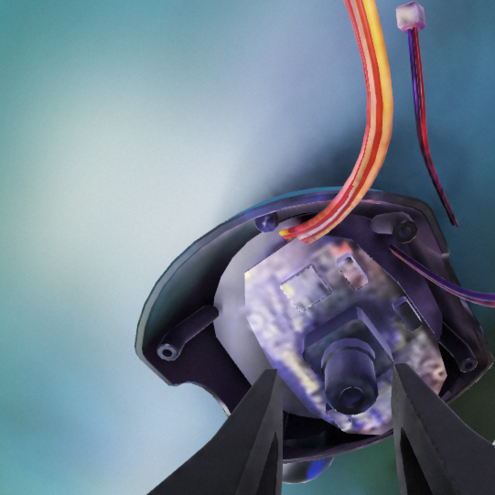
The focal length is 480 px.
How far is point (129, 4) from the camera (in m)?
0.12
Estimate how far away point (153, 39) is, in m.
0.13
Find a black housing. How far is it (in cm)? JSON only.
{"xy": [195, 292], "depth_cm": 13.0}
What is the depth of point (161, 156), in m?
0.14
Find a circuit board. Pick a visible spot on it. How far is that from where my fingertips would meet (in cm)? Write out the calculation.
Where the fingertips would meet: at (336, 385), depth ≈ 10.9 cm
Circuit board: at (370, 319), depth ≈ 12.1 cm
Ahead = object depth − fingertip depth = 12.1 − 10.9 = 1.2 cm
Right of the fingertips ≈ 0.9 cm
Down from the fingertips ≈ -1.4 cm
Distance = √(ahead² + right² + down²) = √(1.2² + 0.9² + (-1.4)²) = 2.1 cm
